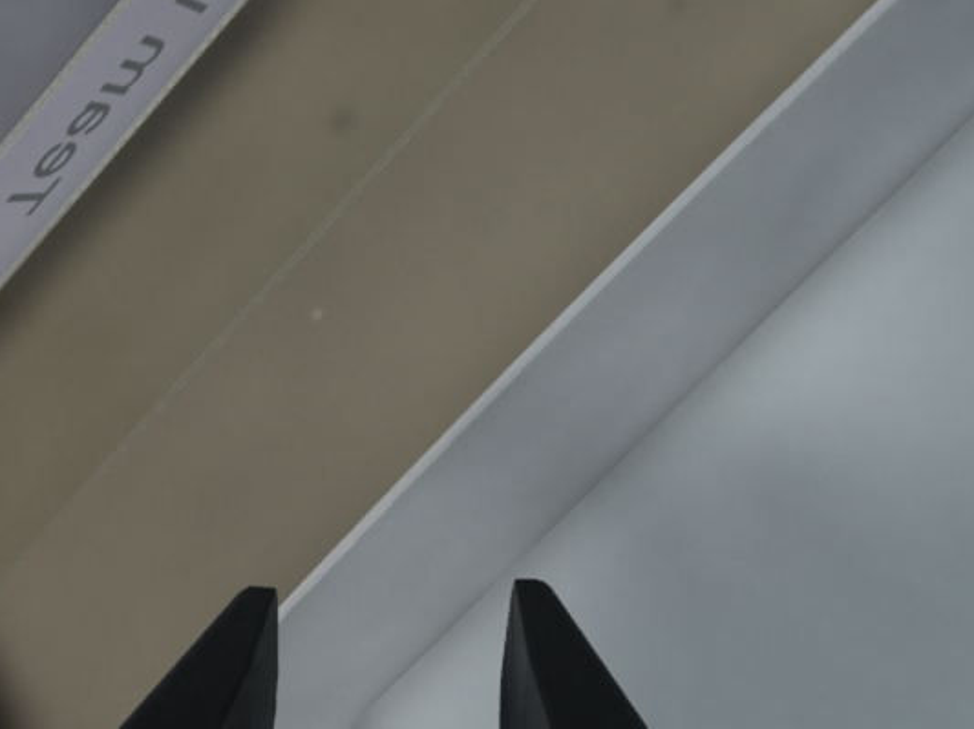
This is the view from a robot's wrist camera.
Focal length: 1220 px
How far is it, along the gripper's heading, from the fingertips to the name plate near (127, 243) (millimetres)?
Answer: about 148 millimetres
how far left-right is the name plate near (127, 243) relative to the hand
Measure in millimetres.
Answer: left by 65 millimetres
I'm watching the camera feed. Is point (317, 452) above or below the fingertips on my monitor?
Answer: above
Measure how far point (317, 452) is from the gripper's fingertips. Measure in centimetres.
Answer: about 12.1 centimetres
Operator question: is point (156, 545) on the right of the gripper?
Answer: no
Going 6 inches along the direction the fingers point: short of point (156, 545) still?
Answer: no
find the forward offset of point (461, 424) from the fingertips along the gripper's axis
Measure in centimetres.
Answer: about 5.1 centimetres
